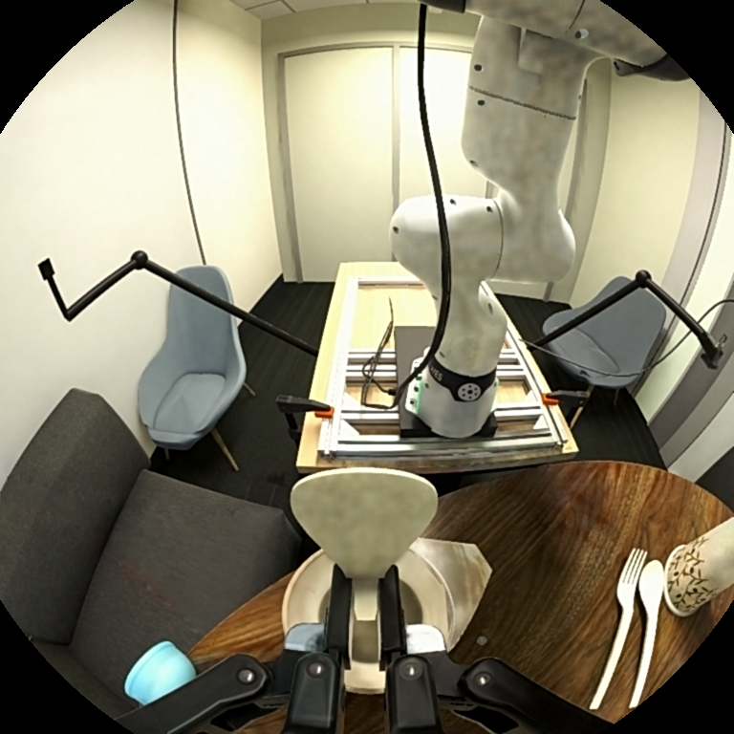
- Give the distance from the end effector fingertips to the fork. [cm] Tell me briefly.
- The straight-line distance between the gripper tips and the fork is 25.9 cm.
